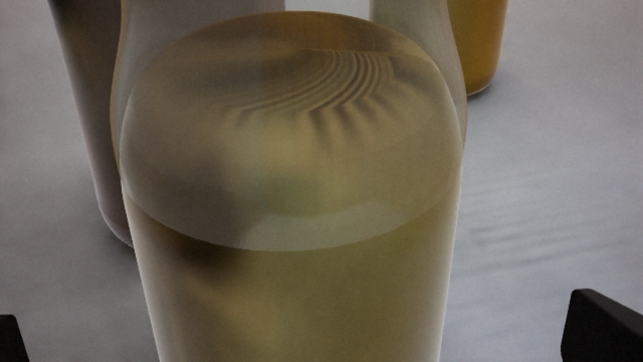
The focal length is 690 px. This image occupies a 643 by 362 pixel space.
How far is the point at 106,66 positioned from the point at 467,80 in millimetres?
157

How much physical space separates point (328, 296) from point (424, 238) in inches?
0.72

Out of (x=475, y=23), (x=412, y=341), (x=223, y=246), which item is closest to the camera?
(x=223, y=246)

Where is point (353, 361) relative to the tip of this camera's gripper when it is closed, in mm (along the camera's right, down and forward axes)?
(9, 6, 4)

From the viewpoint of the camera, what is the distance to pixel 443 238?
0.118 metres

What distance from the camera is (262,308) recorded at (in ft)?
0.356

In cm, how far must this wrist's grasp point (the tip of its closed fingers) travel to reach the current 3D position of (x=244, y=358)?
1.1

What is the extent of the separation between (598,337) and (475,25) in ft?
0.605

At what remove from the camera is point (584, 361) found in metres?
0.109

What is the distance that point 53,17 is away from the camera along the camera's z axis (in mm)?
176

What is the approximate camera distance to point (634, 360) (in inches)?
3.63

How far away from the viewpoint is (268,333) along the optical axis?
0.112m

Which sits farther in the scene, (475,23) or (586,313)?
(475,23)

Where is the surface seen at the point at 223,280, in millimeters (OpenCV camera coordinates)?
(-15, 15, 107)

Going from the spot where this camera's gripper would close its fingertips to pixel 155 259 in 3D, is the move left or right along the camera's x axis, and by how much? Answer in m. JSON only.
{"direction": "left", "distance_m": 0.024}

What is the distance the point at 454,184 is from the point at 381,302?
23 mm

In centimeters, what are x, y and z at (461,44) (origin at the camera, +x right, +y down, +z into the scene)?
(5.5, -5.3, 26.9)

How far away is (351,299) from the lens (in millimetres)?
109

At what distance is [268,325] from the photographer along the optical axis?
4.35 inches

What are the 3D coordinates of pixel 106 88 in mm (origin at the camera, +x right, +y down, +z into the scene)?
(-54, -23, 175)

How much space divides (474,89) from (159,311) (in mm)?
196

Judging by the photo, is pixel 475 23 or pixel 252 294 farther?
pixel 475 23

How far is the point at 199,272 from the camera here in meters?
0.108

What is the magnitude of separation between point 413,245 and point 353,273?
0.011 m

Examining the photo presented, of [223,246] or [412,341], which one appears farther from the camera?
[412,341]

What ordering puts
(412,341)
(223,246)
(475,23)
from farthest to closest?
(475,23)
(412,341)
(223,246)
